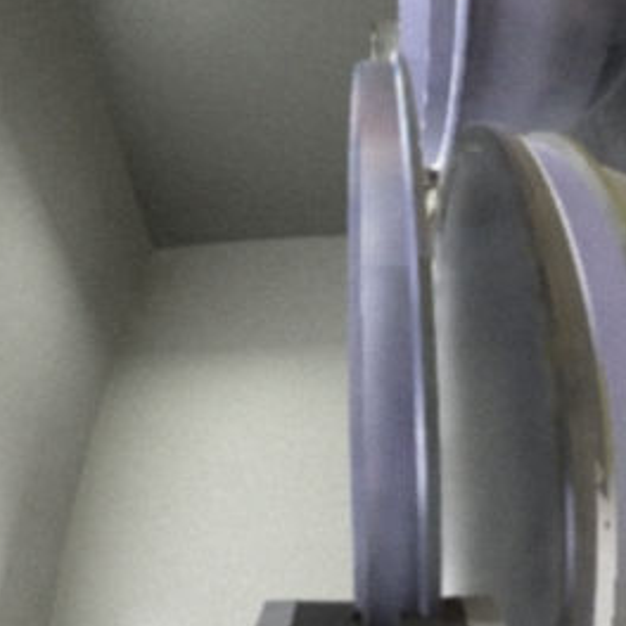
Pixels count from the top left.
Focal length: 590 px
Give me the depth of the spot at pixel (615, 302). Give it in cm.

10.5

How far does the spot at pixel (513, 534) lie from the point of view of this shot (cm)?

13.2

Please tell me the depth of the spot at pixel (439, 96) as seen from the camera. Give it in cm.

25.0

What's the z-distance of the spot at pixel (622, 131) from the camera (cm)?

31.7

